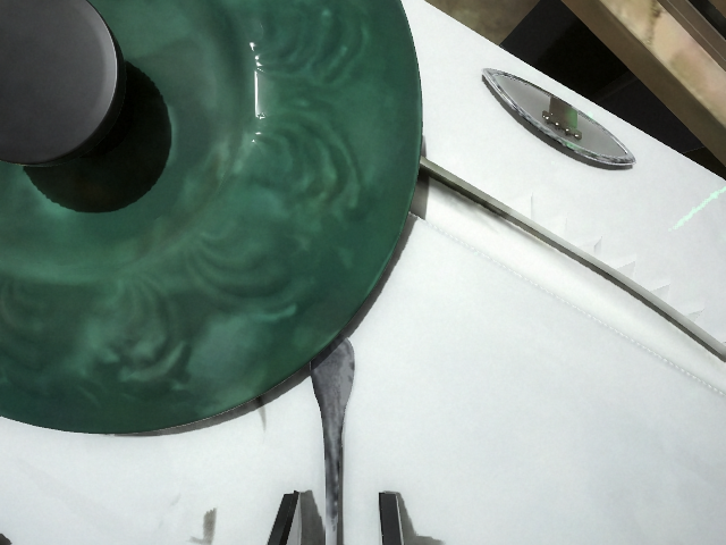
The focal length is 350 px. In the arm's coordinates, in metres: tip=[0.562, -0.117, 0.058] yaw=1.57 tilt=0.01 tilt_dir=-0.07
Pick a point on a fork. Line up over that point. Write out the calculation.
Fork: pixel (337, 354)
Going straight down, the gripper lands at: (342, 497)
Error right in the picture ≈ -0.002 m
Error up in the picture ≈ 0.063 m
Picture right, in the arm's axes = (cos(yaw), sin(yaw)) = (cos(1.57), sin(1.57)) = (0.001, 1.000)
Picture up, in the arm's axes = (-sin(yaw), cos(yaw)) = (-1.000, 0.001)
Move = error right × picture right + error up × picture up = -0.002 × (0.001, 1.000) + 0.063 × (-1.000, 0.001) = (-0.063, -0.002) m
Target = tip + move = (0.562, -0.117) + (-0.063, -0.002) = (0.499, -0.119) m
Length of the move = √((-0.063)² + (-0.002)²) = 0.063 m
Lined up to begin with (within 0.02 m)? 0.063 ≥ 0.02, so no
